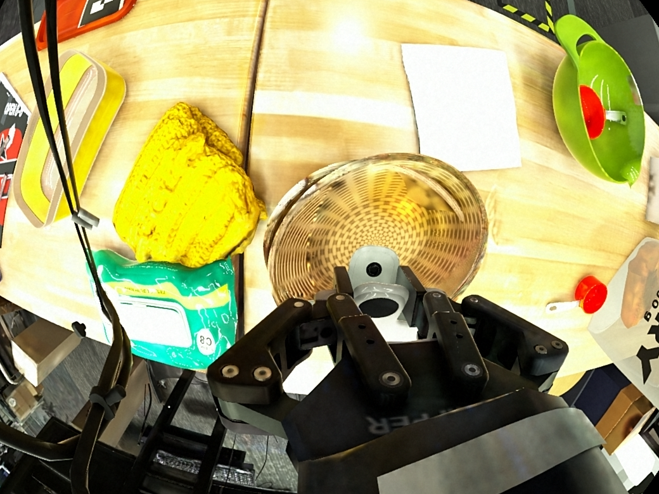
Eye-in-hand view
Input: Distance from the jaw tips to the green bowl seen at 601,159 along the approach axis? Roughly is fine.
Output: approximately 12 centimeters
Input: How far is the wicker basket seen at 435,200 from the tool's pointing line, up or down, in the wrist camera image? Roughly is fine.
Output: 4 centimeters up
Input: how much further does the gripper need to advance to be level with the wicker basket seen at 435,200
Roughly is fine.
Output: approximately 11 centimeters
